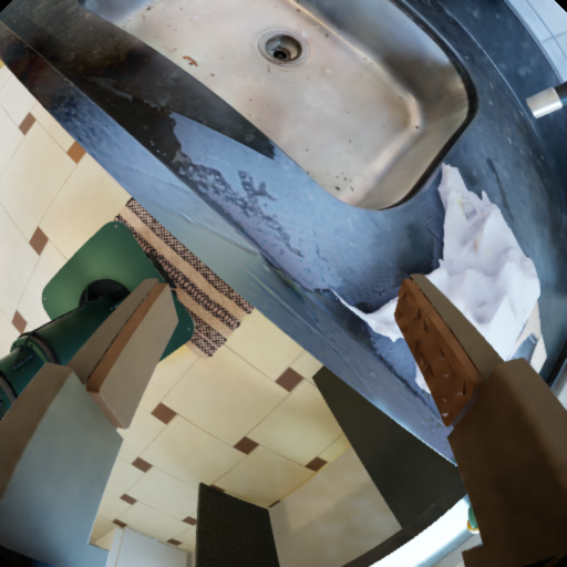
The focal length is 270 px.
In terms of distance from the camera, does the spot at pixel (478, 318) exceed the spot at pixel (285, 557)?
no
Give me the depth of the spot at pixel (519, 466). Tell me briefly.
Around 20 mm.
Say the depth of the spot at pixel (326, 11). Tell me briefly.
Its depth is about 310 mm.
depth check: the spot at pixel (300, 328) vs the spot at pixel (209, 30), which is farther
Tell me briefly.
The spot at pixel (209, 30) is deeper.
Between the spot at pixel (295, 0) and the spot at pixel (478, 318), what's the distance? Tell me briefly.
About 615 mm.
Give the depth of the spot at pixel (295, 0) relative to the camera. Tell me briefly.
Depth: 313 mm.
